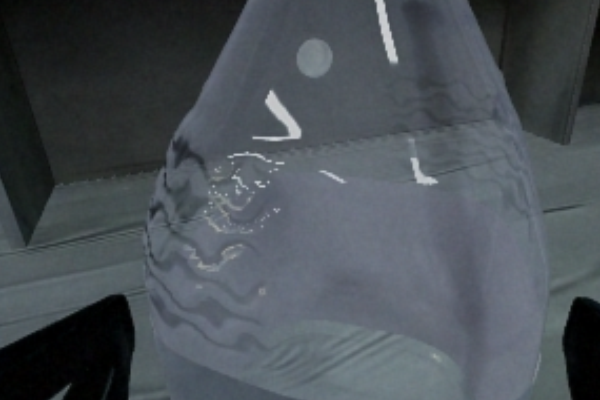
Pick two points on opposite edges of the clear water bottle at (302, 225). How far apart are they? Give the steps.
True span: about 5.0 cm
Endpoints: (145, 225), (544, 225)
Apparent span = 544 - 145 = 399 px
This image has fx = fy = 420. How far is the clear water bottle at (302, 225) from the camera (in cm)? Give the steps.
Depth = focal length * true span / apparent span = 420 * 5.0 / 399 = 5.3 cm
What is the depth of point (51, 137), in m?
0.455
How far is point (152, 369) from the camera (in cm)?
24.1
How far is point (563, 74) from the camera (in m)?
0.533
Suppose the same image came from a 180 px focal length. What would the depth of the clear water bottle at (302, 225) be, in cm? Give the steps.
Depth = focal length * true span / apparent span = 180 * 5.0 / 399 = 2.3 cm
